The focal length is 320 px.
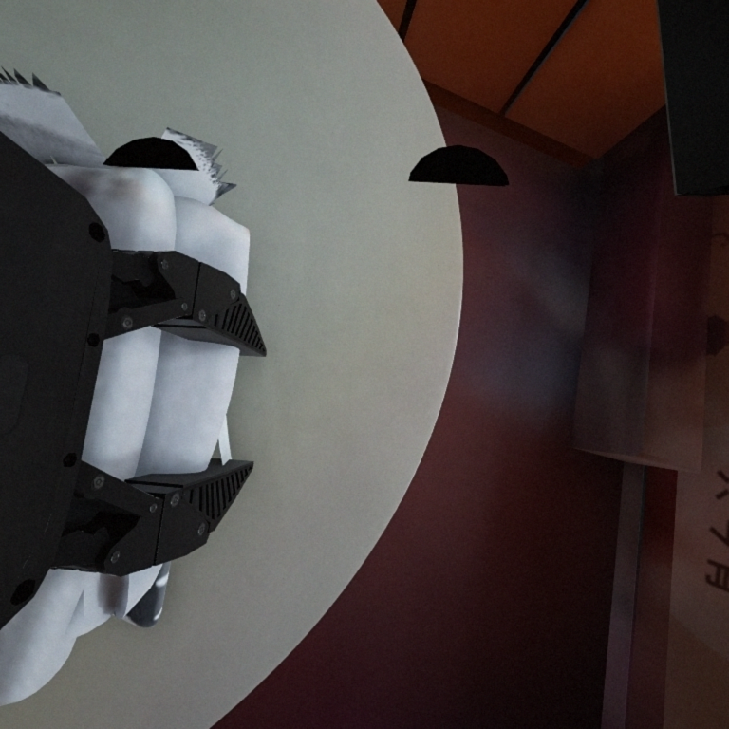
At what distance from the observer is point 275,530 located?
227 millimetres

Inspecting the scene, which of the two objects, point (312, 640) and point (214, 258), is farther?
point (312, 640)

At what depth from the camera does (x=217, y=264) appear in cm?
17.4

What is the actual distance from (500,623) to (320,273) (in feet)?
3.90

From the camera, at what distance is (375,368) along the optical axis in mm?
258

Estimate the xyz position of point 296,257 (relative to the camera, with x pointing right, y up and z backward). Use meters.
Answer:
(-0.053, 0.084, -0.256)

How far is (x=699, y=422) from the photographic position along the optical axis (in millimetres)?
937

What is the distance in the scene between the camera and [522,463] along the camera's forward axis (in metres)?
1.05

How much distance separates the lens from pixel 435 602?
3.069ft

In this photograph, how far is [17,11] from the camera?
0.23 metres

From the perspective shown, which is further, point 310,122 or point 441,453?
point 441,453

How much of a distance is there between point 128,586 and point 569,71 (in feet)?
4.73

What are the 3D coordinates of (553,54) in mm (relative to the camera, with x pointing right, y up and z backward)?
(540, 884, -927)

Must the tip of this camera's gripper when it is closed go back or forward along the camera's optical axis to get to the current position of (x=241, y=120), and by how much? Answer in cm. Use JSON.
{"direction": "forward", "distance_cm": 6.1}

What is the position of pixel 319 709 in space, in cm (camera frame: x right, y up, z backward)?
(-11.6, -88.7, -83.6)

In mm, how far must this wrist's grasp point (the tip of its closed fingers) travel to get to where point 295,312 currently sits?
86

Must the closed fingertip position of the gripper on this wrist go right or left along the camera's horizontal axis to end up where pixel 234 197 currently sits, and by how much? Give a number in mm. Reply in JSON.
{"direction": "left", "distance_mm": 25}

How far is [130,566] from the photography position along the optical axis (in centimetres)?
10.1

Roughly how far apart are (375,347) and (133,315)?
182 mm

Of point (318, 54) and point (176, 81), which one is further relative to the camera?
point (318, 54)

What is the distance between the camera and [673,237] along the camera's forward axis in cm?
101.2

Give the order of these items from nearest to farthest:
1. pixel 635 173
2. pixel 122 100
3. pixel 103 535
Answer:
pixel 103 535, pixel 122 100, pixel 635 173

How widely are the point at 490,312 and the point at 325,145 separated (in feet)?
3.10

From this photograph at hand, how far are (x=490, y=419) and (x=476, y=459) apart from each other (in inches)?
5.45

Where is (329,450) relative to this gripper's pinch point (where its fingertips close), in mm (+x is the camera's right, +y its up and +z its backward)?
(49, -38, -43)

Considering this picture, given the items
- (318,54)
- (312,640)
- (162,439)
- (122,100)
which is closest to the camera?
(162,439)

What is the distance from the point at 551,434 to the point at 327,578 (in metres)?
1.09
